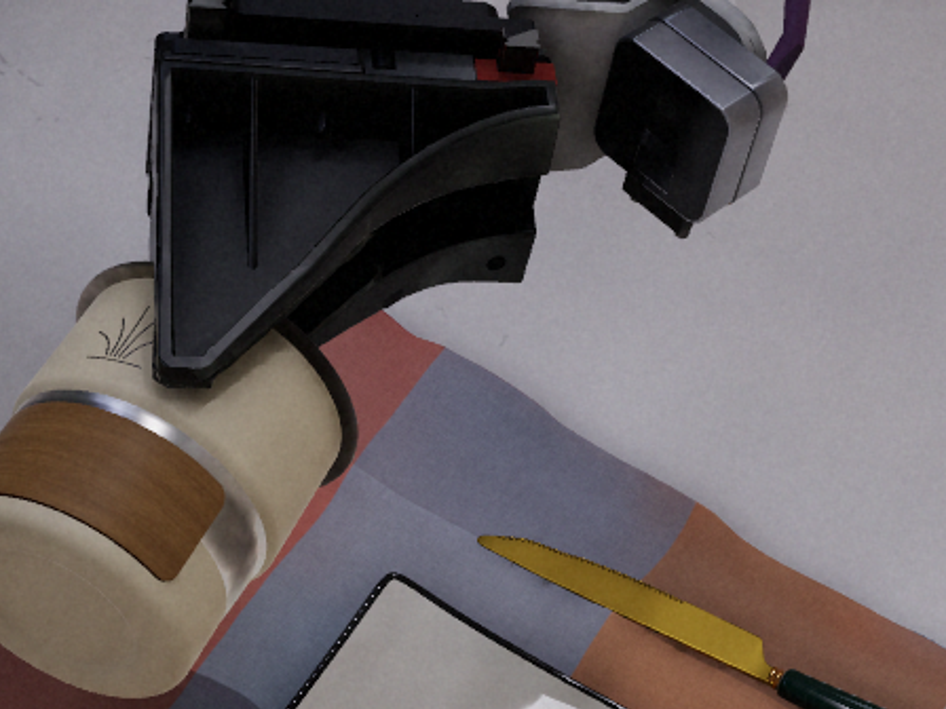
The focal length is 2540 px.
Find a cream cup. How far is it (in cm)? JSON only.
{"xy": [146, 556], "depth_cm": 57.5}
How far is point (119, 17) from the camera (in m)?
1.003
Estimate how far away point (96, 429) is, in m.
0.586
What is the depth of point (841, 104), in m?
1.041
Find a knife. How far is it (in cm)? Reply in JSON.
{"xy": [731, 638], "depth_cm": 86.2}
